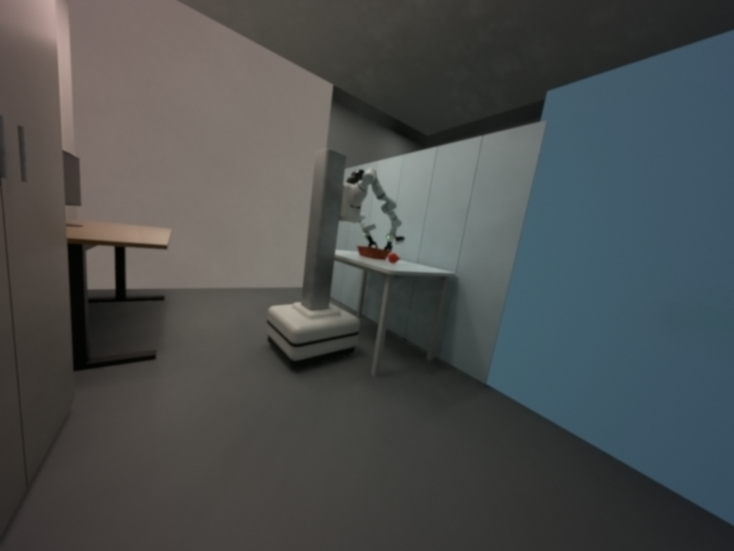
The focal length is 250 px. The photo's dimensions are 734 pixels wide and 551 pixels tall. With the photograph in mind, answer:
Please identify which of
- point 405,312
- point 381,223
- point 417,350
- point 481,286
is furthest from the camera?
point 381,223

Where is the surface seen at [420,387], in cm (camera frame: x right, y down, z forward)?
(35.4, 74.4, 165.4)

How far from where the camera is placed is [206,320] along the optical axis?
7.285 feet

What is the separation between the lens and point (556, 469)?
1.149 meters

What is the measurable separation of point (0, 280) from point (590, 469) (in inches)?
88.39

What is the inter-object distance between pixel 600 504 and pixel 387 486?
2.889 feet

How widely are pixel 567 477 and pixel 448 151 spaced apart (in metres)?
2.148

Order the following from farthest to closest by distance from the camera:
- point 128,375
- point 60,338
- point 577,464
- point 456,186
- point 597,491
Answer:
point 456,186 → point 128,375 → point 577,464 → point 597,491 → point 60,338

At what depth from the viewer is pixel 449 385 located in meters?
1.725

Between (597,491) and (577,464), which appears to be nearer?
(597,491)

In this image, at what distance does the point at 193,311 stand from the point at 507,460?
8.740ft

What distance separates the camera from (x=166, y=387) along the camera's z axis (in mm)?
1320

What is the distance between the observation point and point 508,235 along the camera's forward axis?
5.444 feet

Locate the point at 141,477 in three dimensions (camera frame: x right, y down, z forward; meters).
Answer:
(-0.787, 0.707, 0.867)

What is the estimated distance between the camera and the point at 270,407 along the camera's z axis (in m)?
1.285

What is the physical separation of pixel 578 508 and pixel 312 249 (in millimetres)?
1817

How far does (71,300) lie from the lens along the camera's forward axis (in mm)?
1287

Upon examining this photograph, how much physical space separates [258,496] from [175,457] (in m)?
0.379

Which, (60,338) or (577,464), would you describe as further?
(577,464)

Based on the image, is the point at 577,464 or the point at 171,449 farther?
the point at 577,464

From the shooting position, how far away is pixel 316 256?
5.629 ft

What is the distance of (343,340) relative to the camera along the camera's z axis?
181.0 centimetres

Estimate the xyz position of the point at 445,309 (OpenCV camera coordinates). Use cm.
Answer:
(64.7, 28.0, 203.7)
